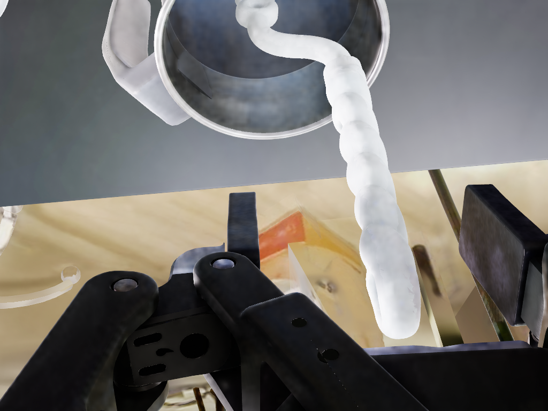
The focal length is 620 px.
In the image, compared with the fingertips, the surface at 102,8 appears higher.
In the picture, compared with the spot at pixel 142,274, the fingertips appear higher.
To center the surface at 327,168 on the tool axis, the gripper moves 0.052 m right and 0.138 m down.
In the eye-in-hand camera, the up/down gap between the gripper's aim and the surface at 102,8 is 0.021 m up.
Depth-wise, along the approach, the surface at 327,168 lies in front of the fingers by 0.400 m.
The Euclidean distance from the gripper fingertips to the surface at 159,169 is 0.422 m.
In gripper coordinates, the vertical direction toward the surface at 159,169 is down.
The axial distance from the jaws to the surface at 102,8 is 0.318 m.
